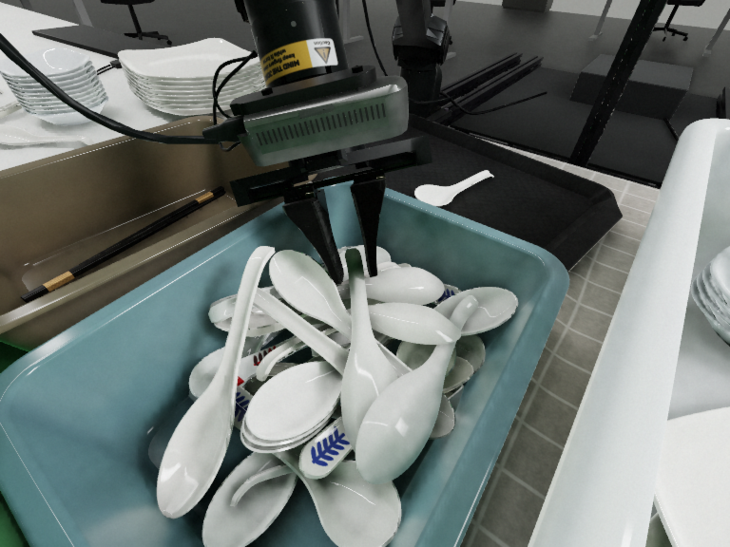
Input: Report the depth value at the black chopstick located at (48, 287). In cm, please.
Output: around 33.5 cm
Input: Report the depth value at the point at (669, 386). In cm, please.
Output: around 12.4 cm
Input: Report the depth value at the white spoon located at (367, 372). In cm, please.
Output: around 21.1 cm
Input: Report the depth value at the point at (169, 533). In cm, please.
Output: around 18.3 cm
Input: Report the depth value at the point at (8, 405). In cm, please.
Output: around 17.1 cm
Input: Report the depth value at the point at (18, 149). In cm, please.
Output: around 56.8 cm
